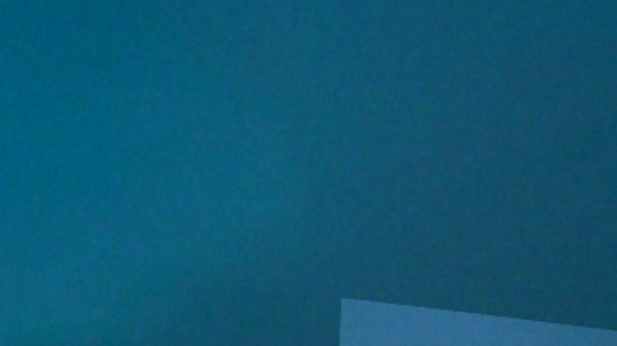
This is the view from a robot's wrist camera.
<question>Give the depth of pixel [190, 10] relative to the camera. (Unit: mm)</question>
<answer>175 mm.</answer>
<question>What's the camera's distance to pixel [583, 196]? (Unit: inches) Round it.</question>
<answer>6 in.</answer>
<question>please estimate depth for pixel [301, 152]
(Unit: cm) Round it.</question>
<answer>16 cm.</answer>
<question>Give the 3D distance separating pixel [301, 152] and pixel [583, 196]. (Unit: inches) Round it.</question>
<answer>2 in.</answer>
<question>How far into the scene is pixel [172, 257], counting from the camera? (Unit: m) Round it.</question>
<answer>0.16 m.</answer>
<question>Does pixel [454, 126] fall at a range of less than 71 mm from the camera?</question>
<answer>No.</answer>
